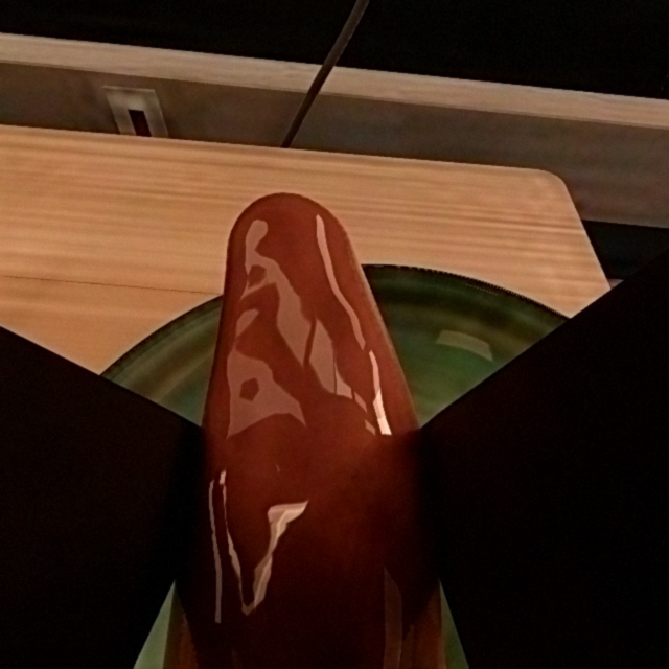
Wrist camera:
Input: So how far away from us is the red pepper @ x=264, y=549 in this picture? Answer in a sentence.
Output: The photo places the red pepper @ x=264, y=549 at a depth of 5.1 centimeters.
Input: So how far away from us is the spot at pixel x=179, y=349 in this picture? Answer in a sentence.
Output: The photo places the spot at pixel x=179, y=349 at a depth of 13.5 centimeters.
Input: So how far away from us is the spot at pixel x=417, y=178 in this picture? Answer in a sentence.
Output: The photo places the spot at pixel x=417, y=178 at a depth of 28.2 centimeters.
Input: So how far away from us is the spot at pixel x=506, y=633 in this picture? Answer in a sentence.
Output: The photo places the spot at pixel x=506, y=633 at a depth of 4.0 centimeters.
